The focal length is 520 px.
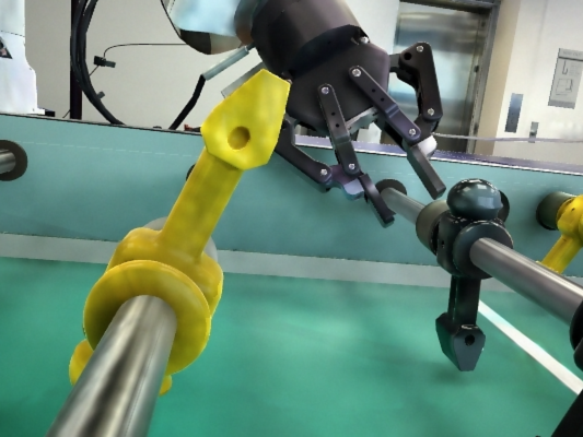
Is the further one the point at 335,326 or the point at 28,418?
the point at 335,326

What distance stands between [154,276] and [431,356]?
0.226 m

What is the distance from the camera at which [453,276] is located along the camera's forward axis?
287 mm

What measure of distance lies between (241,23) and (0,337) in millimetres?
260

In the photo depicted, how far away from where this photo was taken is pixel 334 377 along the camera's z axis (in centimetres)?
27.5

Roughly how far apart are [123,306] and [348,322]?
240mm

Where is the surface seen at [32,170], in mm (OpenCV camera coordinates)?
(-197, -36, 400)

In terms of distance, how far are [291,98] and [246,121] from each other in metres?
0.243

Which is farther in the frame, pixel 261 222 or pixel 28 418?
pixel 261 222

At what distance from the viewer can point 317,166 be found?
35.4 cm

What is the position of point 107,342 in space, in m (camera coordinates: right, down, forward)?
(-0.038, 0.026, 0.109)

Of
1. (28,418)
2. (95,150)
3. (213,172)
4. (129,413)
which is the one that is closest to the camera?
(129,413)

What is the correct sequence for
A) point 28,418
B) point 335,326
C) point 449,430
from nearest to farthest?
point 28,418 → point 449,430 → point 335,326

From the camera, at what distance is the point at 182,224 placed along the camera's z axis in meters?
0.140

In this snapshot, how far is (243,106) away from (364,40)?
267 mm

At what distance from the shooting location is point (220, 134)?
0.440 feet

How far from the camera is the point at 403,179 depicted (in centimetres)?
43.2

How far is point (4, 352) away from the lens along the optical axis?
0.266 metres

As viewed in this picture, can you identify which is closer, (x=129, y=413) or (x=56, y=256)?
(x=129, y=413)

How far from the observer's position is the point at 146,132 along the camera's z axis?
0.403 meters

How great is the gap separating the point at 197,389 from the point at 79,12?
0.289m

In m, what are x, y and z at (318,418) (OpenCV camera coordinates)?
(0.012, 0.091, 0.236)

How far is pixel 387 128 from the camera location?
0.377 meters
